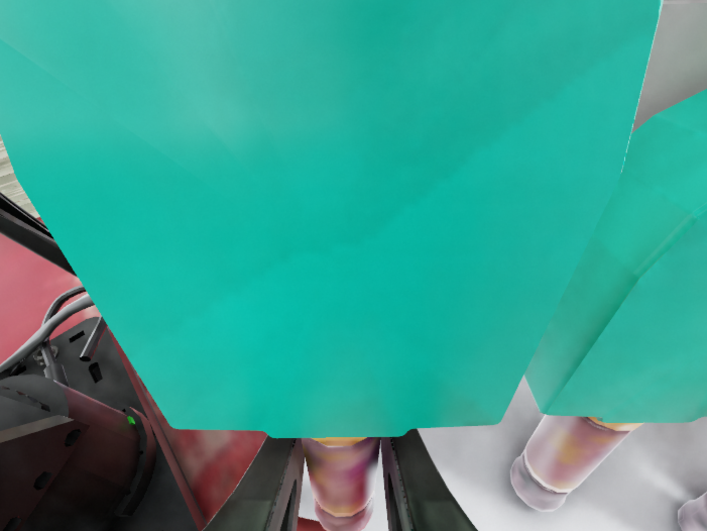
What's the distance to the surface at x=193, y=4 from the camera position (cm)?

About 2.3 centimetres.

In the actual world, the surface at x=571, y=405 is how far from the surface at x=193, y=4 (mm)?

About 104 millimetres.

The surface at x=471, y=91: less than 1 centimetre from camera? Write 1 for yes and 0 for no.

0

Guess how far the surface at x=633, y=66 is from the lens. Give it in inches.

About 1.0 inches.

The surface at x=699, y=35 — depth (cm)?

About 7.0 centimetres.

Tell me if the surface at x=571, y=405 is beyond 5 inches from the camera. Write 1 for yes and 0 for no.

0

